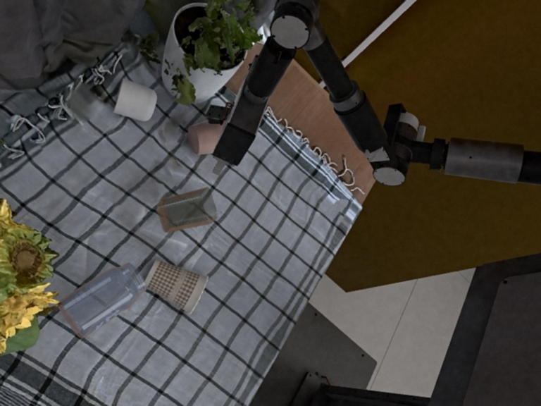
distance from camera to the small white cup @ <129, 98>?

About 78.9cm from the camera.

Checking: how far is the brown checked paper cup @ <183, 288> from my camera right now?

Close to 73.1cm.

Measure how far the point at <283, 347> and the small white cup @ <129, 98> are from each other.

Somewhere around 81.7cm.

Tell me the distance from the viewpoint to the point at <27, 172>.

I'd say 72.9cm.

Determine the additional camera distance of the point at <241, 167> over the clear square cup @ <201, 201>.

13.4cm farther.

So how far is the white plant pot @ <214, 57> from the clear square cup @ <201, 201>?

The distance is about 25.4cm.

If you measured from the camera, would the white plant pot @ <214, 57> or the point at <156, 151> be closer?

The white plant pot @ <214, 57>, it seems.

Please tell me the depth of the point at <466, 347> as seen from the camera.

Looks like 54.6cm.

